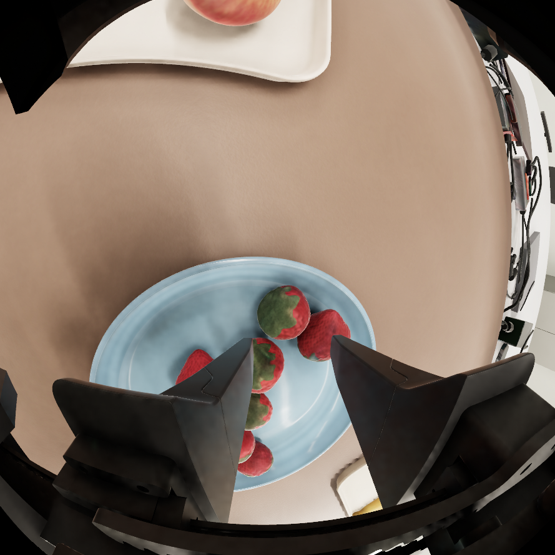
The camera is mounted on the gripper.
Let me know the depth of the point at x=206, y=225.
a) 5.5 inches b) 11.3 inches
a) 5.5 inches

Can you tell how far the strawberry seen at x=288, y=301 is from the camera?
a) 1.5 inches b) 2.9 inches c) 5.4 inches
c) 5.4 inches

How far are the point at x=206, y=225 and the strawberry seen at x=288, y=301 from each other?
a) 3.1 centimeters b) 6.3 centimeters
b) 6.3 centimeters

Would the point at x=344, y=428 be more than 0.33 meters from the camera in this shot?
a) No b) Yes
a) No

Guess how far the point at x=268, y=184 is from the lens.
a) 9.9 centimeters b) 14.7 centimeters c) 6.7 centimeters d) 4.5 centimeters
b) 14.7 centimeters

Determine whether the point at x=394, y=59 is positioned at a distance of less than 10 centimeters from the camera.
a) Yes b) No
b) No

